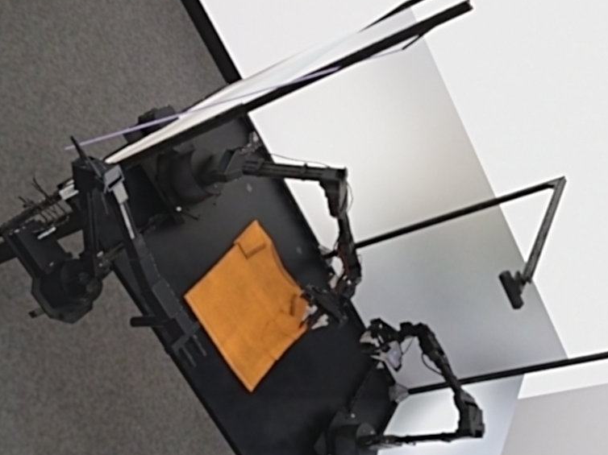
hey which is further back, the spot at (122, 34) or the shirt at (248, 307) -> The spot at (122, 34).
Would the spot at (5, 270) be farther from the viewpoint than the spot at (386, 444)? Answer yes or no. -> Yes.
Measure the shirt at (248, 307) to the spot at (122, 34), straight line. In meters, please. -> 1.55 meters.
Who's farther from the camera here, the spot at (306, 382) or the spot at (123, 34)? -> The spot at (123, 34).
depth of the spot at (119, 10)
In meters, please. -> 3.26 meters.
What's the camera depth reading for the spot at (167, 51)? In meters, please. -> 3.42 meters.
